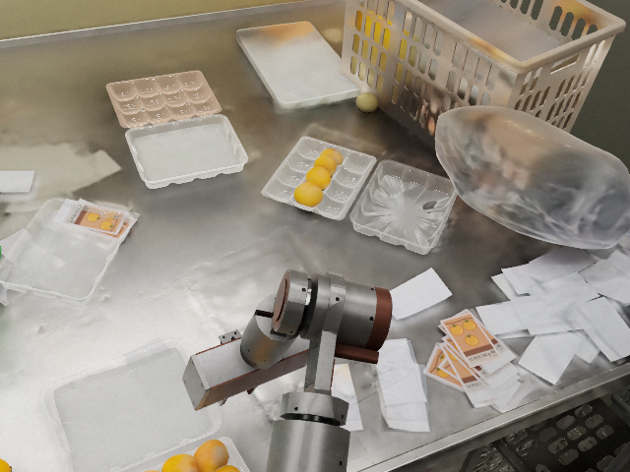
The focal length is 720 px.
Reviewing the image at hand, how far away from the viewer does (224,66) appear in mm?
1690

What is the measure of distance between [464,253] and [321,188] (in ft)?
0.966

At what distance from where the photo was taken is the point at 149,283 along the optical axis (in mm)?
1196

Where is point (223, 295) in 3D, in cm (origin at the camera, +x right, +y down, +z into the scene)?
(-15.2, 9.9, 119.2)

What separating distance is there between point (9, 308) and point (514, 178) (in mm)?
849

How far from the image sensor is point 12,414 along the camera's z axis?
100.5 cm

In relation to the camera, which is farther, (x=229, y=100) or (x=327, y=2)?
(x=327, y=2)

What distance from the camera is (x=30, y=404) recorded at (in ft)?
3.339

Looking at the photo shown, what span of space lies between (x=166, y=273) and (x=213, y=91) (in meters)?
0.555

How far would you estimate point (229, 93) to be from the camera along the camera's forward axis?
1611 millimetres

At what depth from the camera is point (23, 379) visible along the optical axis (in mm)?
1046

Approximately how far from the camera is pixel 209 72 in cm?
166.6

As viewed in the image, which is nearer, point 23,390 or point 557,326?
point 23,390

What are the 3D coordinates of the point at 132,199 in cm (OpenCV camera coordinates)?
(-34.1, -6.9, 133.8)

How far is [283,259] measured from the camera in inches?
49.73

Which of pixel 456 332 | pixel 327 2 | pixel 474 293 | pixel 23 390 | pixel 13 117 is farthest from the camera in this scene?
pixel 327 2

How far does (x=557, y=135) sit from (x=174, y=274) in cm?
68.8
